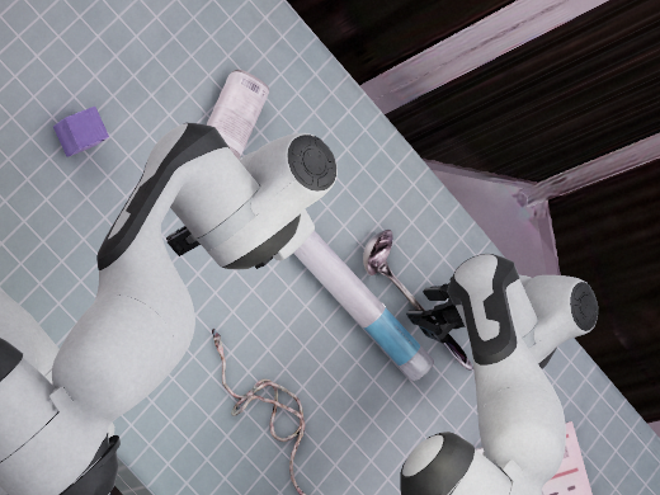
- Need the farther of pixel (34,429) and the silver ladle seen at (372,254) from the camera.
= silver ladle seen at (372,254)
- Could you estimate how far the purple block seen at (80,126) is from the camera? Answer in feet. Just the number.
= 9.3
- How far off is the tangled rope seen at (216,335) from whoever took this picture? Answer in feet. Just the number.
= 9.5
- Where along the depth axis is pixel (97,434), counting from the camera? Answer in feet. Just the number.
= 6.8
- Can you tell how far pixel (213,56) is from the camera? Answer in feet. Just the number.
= 9.9
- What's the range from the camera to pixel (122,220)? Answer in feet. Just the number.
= 7.2
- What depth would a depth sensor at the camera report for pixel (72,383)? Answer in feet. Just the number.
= 6.7
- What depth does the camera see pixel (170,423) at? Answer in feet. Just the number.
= 9.4
